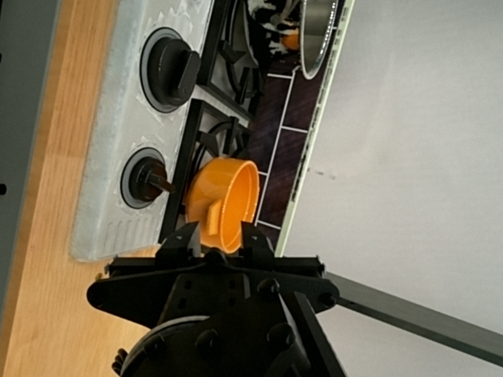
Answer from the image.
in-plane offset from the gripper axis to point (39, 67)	108 mm left / 105 mm up
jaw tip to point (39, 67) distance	151 mm
